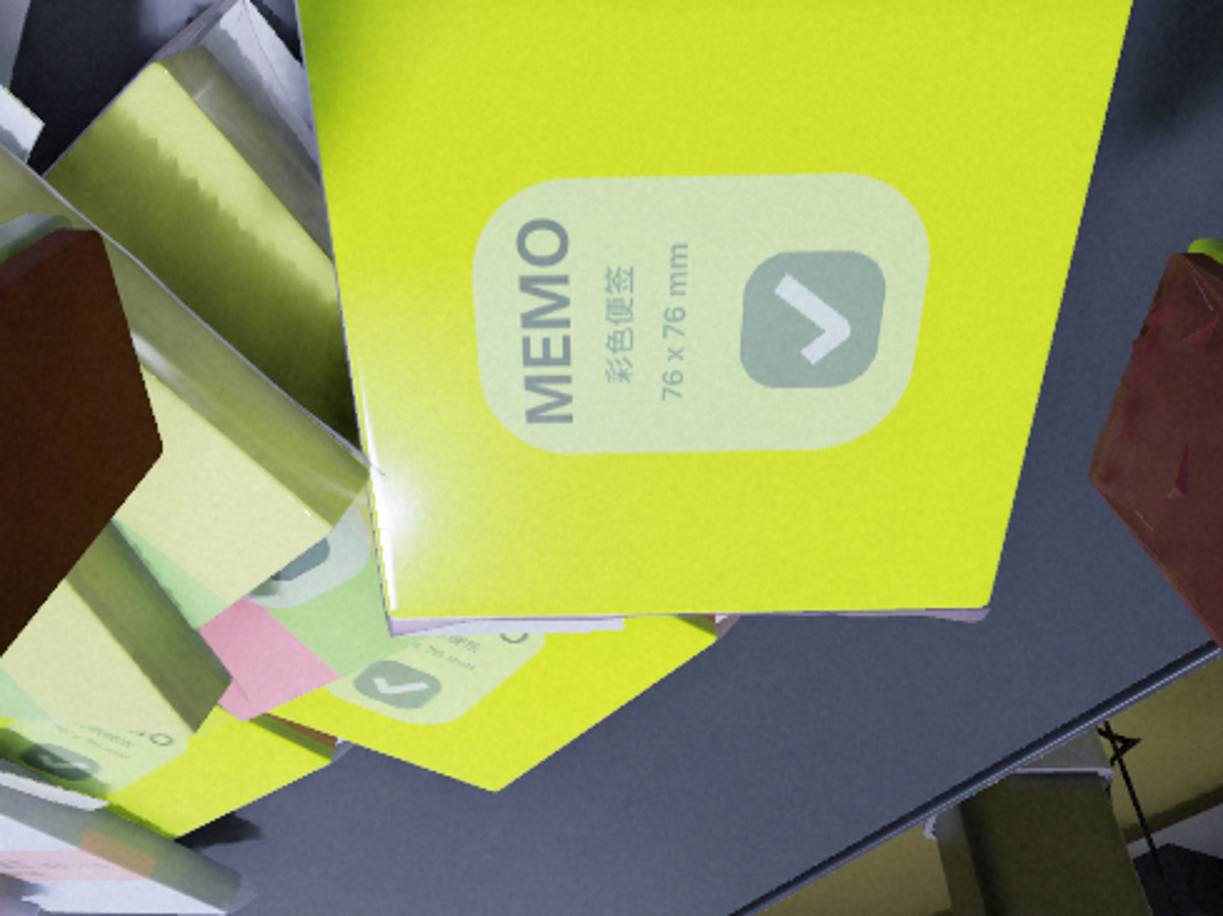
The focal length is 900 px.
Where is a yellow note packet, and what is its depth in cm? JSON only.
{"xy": [543, 118], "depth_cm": 8.7}
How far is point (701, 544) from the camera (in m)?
0.111
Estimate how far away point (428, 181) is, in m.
0.090
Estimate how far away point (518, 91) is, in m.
0.086
